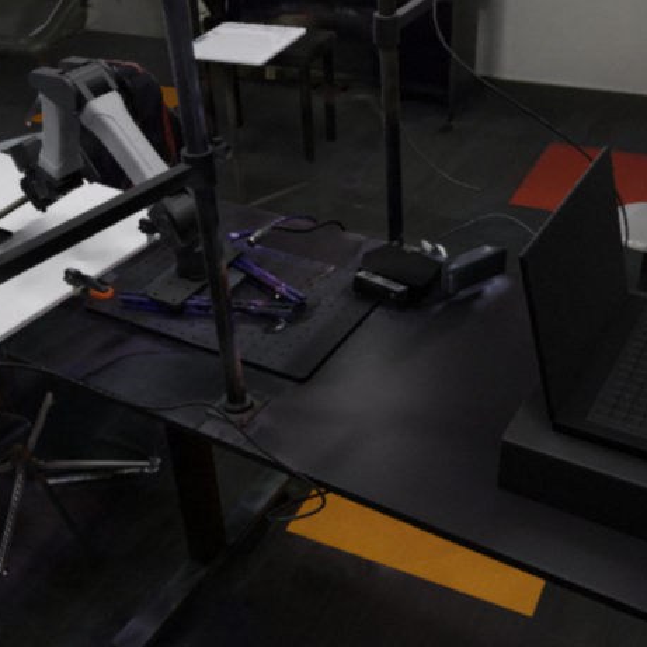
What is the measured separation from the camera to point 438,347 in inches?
55.73

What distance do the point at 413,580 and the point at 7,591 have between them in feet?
3.113

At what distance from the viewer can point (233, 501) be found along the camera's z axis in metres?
2.264

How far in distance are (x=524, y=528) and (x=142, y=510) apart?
4.511 ft

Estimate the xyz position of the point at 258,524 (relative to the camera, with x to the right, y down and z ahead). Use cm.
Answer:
(-16.0, 49.9, 219.7)

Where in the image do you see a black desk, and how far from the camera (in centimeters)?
(381, 385), 134.4 centimeters

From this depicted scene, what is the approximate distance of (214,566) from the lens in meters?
2.009

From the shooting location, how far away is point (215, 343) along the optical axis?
1.434 meters

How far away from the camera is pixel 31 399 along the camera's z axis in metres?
2.645

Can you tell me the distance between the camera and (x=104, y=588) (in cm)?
205.7

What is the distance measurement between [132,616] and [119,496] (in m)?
0.390

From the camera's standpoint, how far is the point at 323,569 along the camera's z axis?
2073 millimetres

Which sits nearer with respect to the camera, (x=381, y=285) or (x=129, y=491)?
(x=381, y=285)

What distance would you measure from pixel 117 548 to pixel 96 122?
3.661ft

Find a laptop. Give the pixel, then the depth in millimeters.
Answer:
(639,382), 1152 millimeters

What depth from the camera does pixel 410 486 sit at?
1.168 meters

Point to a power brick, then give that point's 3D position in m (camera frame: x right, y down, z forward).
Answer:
[411,278], at (0.149, -0.075, 1.506)

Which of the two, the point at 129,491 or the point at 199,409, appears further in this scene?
the point at 129,491

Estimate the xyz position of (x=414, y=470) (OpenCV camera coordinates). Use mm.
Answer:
(123, 198, 1191)

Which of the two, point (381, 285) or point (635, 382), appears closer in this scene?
point (635, 382)
